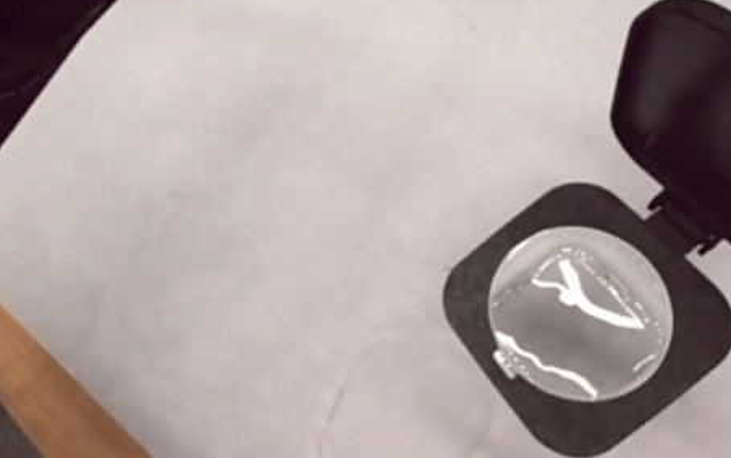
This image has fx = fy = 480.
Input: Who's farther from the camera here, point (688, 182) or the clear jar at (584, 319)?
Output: the clear jar at (584, 319)
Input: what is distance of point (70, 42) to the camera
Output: 104 mm
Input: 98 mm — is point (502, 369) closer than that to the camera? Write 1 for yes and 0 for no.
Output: 0
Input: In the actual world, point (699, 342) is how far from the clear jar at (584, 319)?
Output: 79 mm
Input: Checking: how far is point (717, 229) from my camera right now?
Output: 143 mm
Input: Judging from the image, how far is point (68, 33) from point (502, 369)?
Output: 153 mm
